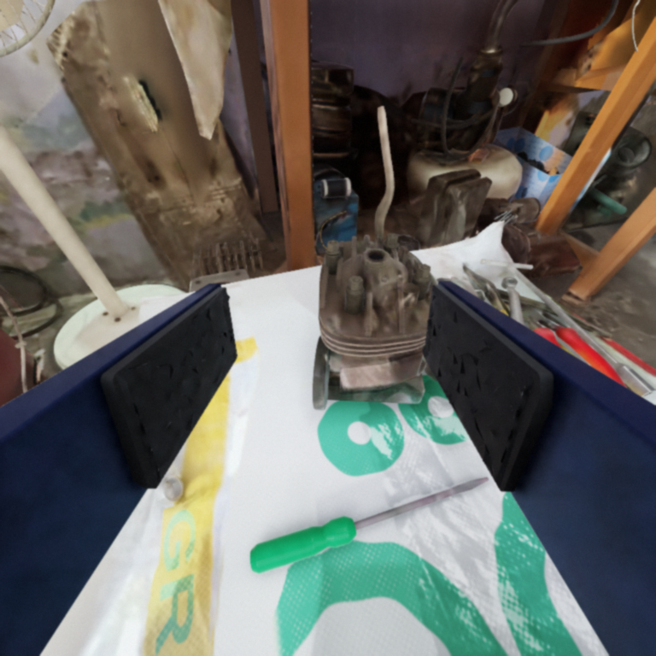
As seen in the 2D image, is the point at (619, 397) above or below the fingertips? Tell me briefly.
The point at (619, 397) appears below the fingertips in the 2D image.
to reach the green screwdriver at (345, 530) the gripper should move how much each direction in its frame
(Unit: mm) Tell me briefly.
Should be 13 mm right, 209 mm down and 62 mm forward.
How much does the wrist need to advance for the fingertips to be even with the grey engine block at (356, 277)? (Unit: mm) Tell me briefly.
138 mm more.
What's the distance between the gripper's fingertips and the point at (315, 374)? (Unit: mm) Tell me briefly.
The gap is 180 mm.
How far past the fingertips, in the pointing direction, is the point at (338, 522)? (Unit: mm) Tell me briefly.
67 mm in the pointing direction.
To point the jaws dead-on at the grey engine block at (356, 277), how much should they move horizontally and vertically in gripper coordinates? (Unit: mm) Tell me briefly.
The gripper should go 20 mm right and 19 mm down.
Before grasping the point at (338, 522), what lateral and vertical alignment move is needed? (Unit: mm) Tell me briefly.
Shift it 7 mm right and 208 mm down.
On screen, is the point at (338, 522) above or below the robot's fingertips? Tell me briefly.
The point at (338, 522) appears below the robot's fingertips in the camera image.
